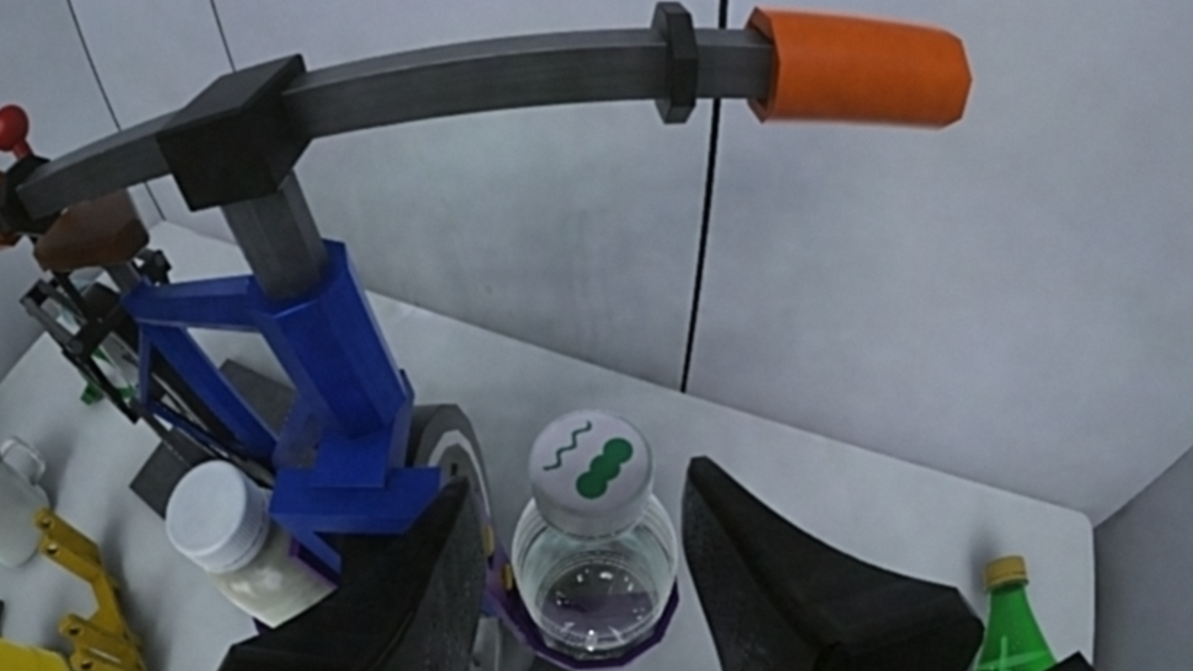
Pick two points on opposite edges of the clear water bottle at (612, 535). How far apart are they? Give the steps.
Real size ≈ 5.1 cm
Edges: (515, 535), (674, 535)
Apparent size = 674 - 515 = 159 px
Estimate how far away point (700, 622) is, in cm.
29.3
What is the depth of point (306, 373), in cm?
12.6
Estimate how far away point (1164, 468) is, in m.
0.230
